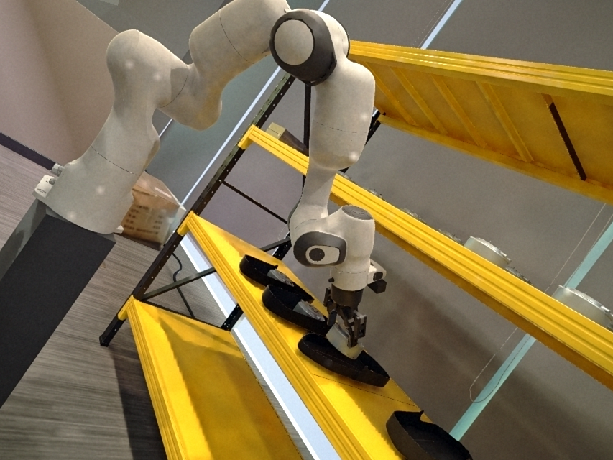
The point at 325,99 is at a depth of seventy-five centimetres.
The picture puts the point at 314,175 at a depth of ninety-two centimetres.
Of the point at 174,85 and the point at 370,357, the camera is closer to the point at 174,85.
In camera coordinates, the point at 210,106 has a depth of ninety centimetres.
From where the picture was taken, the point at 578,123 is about ninety-seven centimetres away.
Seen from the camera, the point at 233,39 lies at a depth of seventy-six centimetres.
